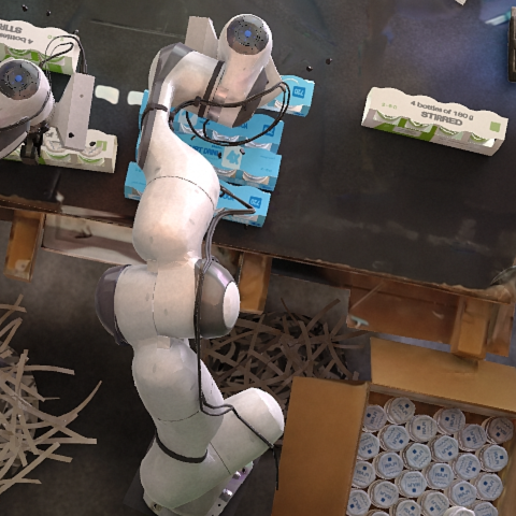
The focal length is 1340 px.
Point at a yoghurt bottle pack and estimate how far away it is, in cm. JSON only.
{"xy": [390, 114], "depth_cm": 258.4}
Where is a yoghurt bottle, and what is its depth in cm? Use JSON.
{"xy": [386, 467], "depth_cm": 269.3}
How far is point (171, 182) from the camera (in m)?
1.982
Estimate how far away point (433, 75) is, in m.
2.710
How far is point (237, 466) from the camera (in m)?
2.183
